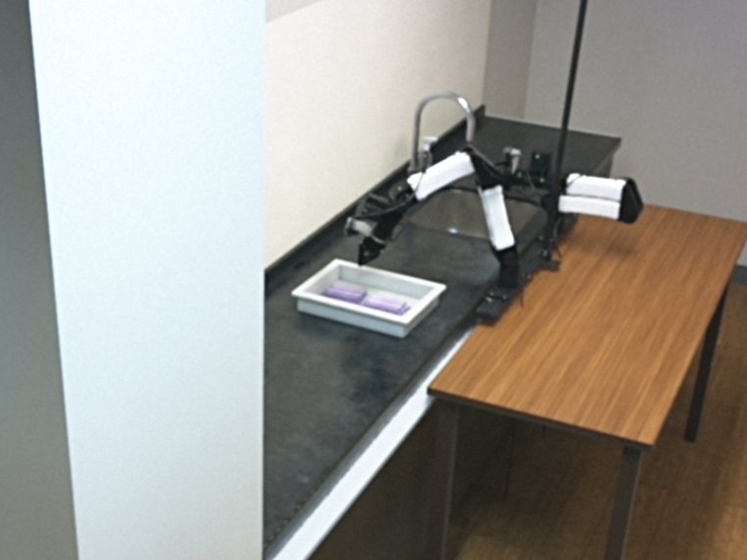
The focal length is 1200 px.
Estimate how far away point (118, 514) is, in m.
1.935
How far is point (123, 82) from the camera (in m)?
1.662
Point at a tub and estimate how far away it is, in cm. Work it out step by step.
Location: (372, 283)
Edges: (304, 282), (428, 312)
Apparent size = √((428 − 304)² + (312 − 282)²) = 128 px
Real size ≈ 37.5 cm
Depth = focal length × real size ÷ apparent size = 1200 × 37.5 ÷ 128 = 351.6 cm
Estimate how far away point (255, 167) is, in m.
2.083
